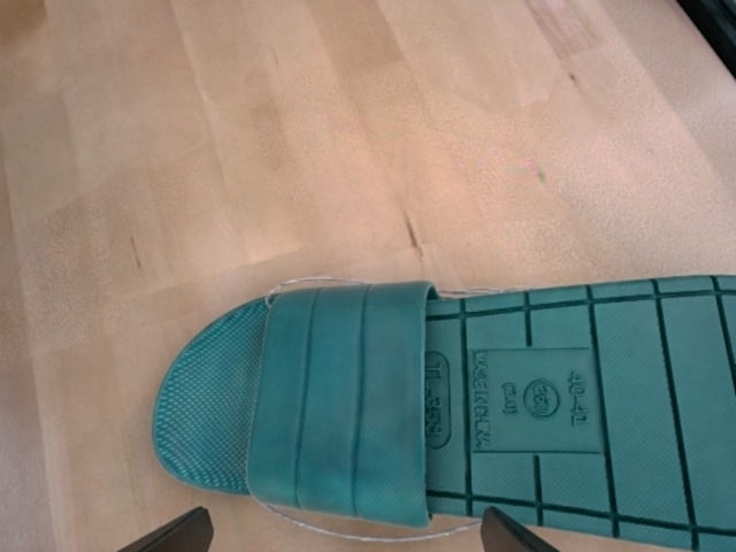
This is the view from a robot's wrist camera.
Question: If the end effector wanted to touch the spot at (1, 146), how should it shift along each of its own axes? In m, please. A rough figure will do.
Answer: left by 0.25 m, up by 0.07 m, forward by 0.21 m

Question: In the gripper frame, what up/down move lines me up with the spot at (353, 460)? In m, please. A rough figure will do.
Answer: down by 0.02 m

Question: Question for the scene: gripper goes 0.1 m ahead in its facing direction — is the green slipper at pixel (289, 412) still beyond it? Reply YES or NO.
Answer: NO

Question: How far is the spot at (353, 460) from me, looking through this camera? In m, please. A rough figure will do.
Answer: 0.14 m

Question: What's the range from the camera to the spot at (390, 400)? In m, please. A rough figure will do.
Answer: 0.14 m

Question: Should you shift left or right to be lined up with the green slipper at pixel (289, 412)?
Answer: left

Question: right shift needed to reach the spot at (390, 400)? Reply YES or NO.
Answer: YES

